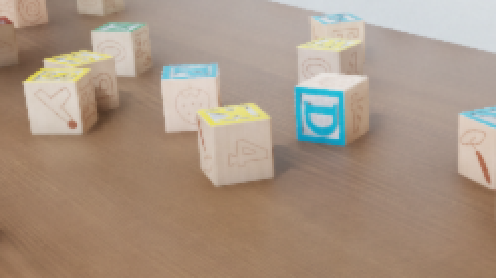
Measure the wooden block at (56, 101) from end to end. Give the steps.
Physical span ≈ 3.7 cm
Edges: (26, 101), (94, 101)
Apparent span = 94 - 26 = 68 px
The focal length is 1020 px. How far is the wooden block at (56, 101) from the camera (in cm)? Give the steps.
Depth = focal length * physical span / apparent span = 1020 * 3.7 / 68 = 55.5 cm
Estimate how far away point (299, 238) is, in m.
0.42
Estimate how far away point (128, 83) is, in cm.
66.2
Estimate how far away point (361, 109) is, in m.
0.54
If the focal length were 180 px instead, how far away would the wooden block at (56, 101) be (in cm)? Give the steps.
Depth = focal length * physical span / apparent span = 180 * 3.7 / 68 = 9.8 cm
